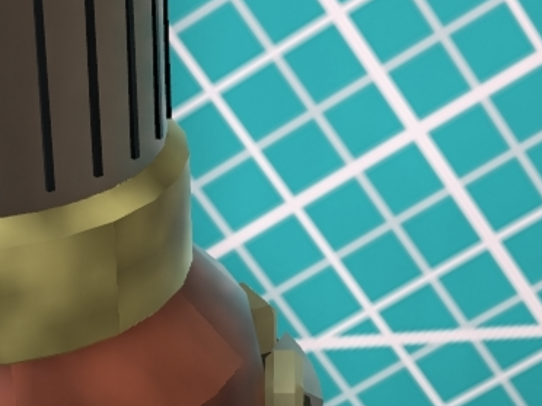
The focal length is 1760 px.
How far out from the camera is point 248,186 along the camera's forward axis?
12.2cm

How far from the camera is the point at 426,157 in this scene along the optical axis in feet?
0.398

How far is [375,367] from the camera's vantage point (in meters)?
0.129

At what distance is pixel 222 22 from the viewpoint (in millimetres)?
117

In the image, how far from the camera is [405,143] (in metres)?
0.121

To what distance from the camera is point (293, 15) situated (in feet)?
0.384

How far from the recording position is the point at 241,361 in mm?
80

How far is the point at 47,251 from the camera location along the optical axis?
0.235ft

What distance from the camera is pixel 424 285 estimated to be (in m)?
0.126
